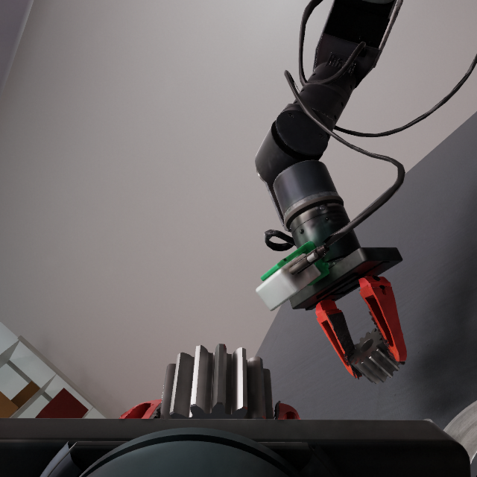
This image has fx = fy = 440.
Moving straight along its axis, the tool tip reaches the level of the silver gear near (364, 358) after 19.7 cm.
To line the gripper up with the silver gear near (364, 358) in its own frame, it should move 11.4 cm to the right and 1.8 cm down.
